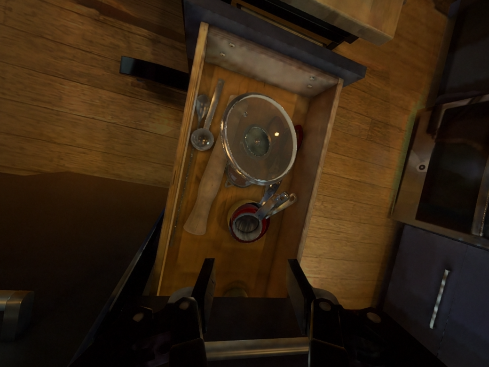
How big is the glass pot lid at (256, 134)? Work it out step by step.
True size ~ 17.0 cm
Endpoints: (237, 96), (279, 181)
Size in the image = sqrt((279 - 237)**2 + (181 - 96)**2) = 95 px
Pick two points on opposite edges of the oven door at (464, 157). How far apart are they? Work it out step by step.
True size ~ 73.6 cm
Endpoints: (442, 234), (482, 95)
Size in the image = sqrt((482 - 442)**2 + (234 - 95)**2) = 145 px
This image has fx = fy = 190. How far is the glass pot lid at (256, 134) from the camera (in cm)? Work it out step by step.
Distance from the camera = focal length * true size / size in the image = 190 * 17.0 / 95 = 34.0 cm
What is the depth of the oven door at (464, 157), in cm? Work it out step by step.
Distance from the camera = focal length * true size / size in the image = 190 * 73.6 / 145 = 96.4 cm
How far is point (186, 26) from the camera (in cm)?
30.0
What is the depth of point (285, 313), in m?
0.30
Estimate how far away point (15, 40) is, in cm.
74.2
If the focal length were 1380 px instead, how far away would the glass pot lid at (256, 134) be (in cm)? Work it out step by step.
Distance from the camera = focal length * true size / size in the image = 1380 * 17.0 / 95 = 246.9 cm
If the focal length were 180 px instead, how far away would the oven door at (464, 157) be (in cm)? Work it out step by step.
Distance from the camera = focal length * true size / size in the image = 180 * 73.6 / 145 = 91.4 cm
